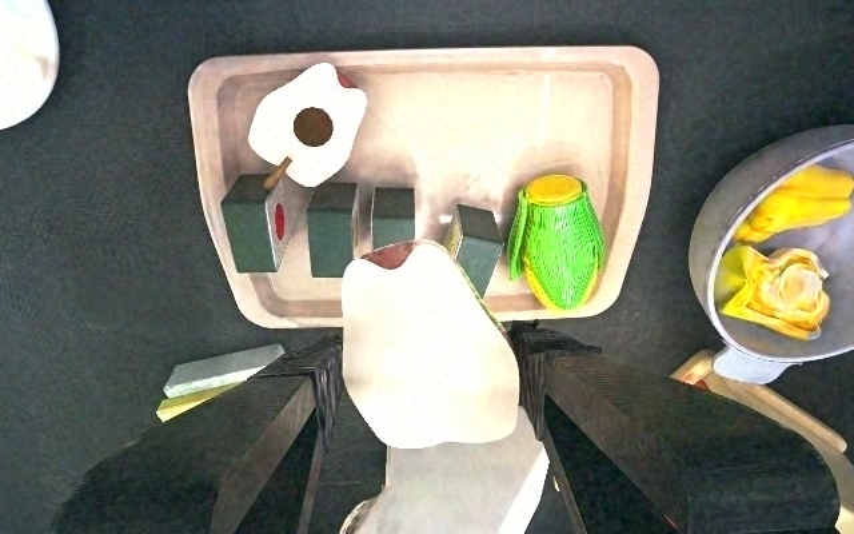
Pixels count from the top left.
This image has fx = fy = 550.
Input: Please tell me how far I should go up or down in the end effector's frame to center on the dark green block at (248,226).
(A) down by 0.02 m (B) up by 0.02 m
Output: (A)
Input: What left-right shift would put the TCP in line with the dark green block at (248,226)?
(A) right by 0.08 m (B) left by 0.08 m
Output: (B)
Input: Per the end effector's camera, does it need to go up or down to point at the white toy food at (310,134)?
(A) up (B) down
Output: (A)
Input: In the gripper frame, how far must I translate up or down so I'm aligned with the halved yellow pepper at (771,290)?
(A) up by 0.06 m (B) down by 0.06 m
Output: (B)
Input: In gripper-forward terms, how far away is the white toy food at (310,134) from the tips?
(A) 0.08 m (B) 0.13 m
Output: (B)
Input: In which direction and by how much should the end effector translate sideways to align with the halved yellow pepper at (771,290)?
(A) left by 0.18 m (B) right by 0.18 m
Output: (B)
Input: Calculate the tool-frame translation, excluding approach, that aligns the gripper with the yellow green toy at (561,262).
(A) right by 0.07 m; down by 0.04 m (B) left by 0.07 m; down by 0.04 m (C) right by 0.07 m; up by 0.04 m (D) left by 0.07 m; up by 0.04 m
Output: (A)
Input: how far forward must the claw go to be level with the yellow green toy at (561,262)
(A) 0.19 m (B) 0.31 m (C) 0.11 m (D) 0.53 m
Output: (C)
